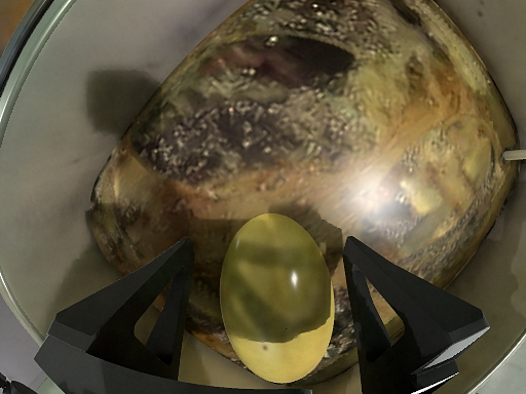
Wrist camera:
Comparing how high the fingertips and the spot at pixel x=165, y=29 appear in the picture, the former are lower.
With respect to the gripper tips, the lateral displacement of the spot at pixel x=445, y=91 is 0.109m to the right.
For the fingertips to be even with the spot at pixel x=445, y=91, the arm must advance 0.037m.
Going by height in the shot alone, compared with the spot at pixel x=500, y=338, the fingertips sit higher.
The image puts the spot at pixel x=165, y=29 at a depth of 0.077m.
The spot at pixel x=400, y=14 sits 0.162m from the gripper's fingertips.
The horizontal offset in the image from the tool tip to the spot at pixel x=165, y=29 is 0.047m to the left.
